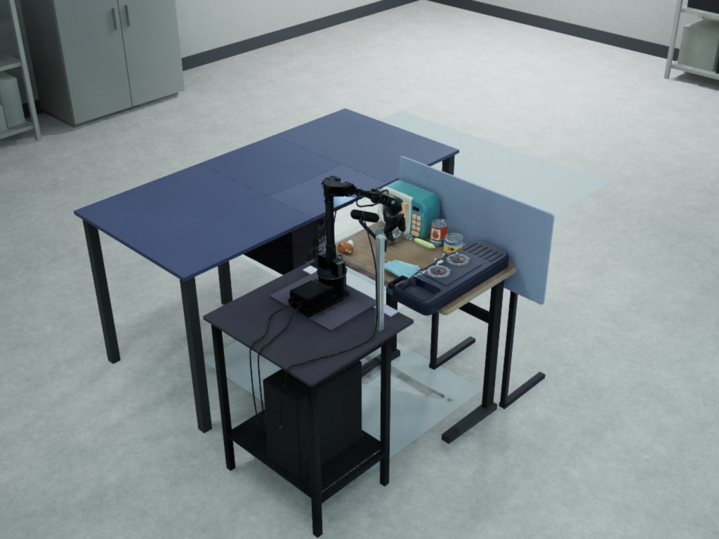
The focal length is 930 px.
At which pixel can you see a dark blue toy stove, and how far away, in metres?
(457, 275), 3.208 metres

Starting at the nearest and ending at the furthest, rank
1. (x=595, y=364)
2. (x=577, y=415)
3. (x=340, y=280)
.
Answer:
(x=340, y=280) → (x=577, y=415) → (x=595, y=364)

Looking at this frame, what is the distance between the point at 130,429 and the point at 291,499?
75.5cm

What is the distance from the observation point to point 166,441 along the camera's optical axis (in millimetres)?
3563

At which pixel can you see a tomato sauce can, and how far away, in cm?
[442,224], 345.5 cm

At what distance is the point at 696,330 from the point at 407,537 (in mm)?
1820

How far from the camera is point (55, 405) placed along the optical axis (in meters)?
3.753

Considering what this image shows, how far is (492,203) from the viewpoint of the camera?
10.917ft

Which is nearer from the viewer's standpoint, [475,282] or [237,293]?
[475,282]

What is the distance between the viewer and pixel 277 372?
3.088 m

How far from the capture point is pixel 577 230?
4.978 m

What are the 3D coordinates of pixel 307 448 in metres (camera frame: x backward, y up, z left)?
(-3.089, -0.598, 0.174)

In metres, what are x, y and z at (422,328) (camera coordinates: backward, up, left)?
(-4.205, -0.266, -0.285)

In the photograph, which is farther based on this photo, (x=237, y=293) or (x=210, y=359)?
(x=237, y=293)

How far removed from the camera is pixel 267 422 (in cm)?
314.2

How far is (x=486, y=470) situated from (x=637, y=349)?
105.6 cm

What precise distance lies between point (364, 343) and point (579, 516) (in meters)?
1.011

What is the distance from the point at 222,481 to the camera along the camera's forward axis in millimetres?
3378

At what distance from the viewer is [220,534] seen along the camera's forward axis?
10.377 ft
